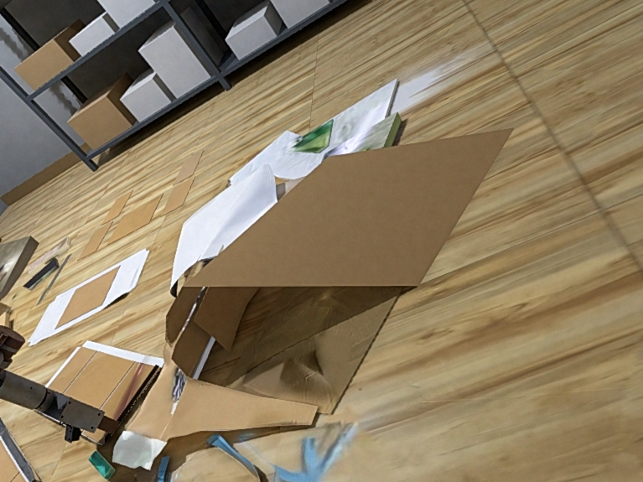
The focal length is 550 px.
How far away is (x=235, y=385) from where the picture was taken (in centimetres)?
104.4

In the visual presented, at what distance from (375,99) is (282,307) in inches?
30.91

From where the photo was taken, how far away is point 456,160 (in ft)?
3.728

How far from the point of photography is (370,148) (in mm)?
1389

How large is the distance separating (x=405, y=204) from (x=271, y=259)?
0.941 ft

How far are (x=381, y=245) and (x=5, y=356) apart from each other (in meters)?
0.701

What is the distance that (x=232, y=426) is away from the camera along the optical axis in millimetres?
939

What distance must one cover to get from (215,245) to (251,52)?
5.199 ft

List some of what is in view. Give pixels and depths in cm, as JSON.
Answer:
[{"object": "black rectangular slab", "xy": [33, 280], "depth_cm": 219.8}, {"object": "white sheet", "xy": [130, 269], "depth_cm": 176.3}]

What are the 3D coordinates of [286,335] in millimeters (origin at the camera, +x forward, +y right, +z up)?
(1063, -69, -185)

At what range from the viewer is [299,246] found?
1.049 m

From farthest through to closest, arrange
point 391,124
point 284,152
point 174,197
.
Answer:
point 174,197 → point 284,152 → point 391,124

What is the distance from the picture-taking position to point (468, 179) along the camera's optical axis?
1.099 metres

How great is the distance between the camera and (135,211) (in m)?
2.156

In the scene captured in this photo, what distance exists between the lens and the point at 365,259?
101.6 centimetres

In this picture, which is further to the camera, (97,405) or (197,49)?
(197,49)

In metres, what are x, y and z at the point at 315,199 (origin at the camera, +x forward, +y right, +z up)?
(1.131, -0.012, 0.087)

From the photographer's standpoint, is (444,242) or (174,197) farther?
(174,197)
